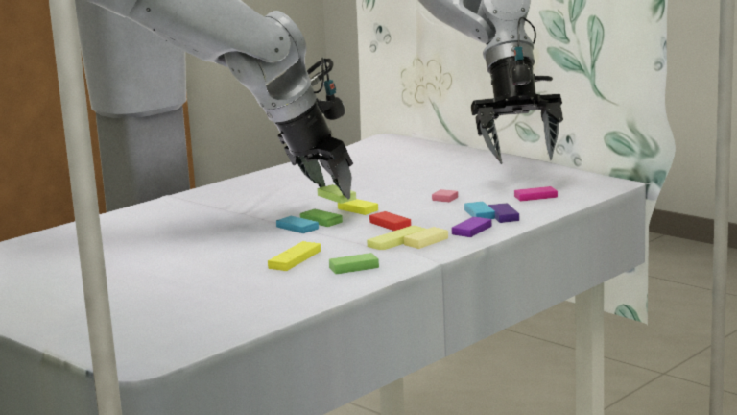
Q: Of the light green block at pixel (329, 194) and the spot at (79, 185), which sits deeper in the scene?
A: light green block at pixel (329, 194)
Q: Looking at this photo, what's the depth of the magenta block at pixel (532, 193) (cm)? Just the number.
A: 190
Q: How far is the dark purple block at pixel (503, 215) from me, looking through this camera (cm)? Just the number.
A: 180
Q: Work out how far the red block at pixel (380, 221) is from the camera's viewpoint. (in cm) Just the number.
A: 181
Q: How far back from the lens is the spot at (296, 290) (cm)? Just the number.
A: 156
